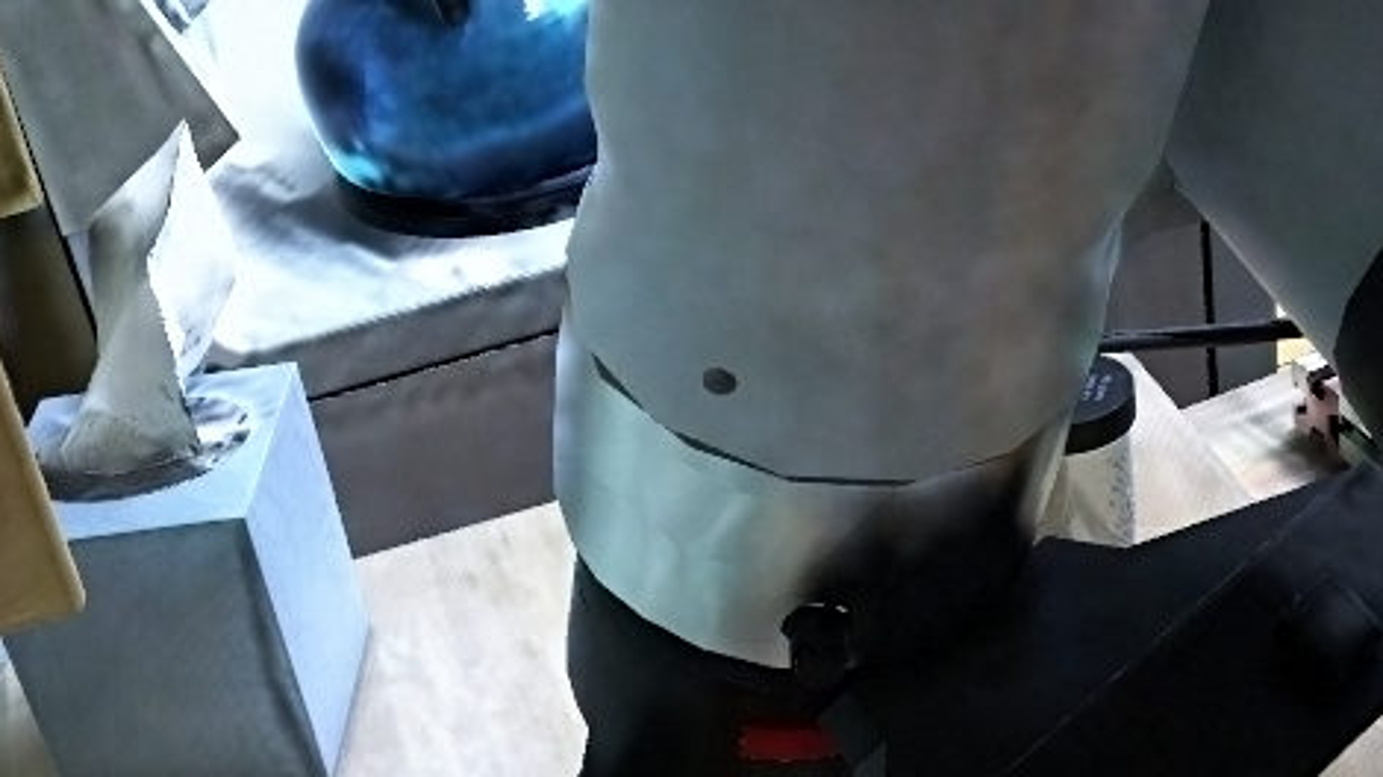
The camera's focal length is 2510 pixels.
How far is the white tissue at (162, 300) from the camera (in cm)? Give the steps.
Physical size ≈ 5.2 cm
Edges: (94, 293), (223, 308)
Size in the image = √((223 − 94)² + (308 − 293)²) = 130 px
Depth = focal length × physical size / size in the image = 2510 × 5.2 / 130 = 100.4 cm
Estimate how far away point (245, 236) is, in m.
1.400
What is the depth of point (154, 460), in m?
0.961
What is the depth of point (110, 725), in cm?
98.9
